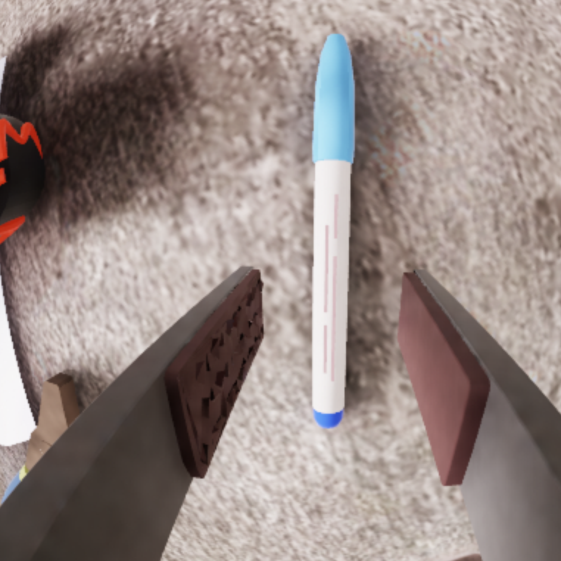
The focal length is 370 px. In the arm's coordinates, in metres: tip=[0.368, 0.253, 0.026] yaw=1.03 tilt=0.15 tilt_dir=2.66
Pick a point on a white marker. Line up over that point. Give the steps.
White marker: at (327, 364)
Where the gripper would land: (334, 292)
Error right in the image ~ -0.001 m
Error up in the image ~ -0.023 m
Image right, in the arm's axes = (cos(yaw), sin(yaw)) = (cos(1.03), sin(1.03)) = (0.515, 0.857)
Image up, in the arm's axes = (-sin(yaw), cos(yaw)) = (-0.857, 0.515)
Move = error right * image right + error up * image up = -0.001 * (0.515, 0.857) + (-0.023) * (-0.857, 0.515) = (0.019, -0.013) m
Goal = tip + move = (0.368, 0.253) + (0.019, -0.013) = (0.387, 0.240) m
Length of the move = sqrt(0.019**2 + (-0.013)**2) = 0.023 m
Lined up before the move (within 0.02 m)? 0.023 >= 0.02, so no
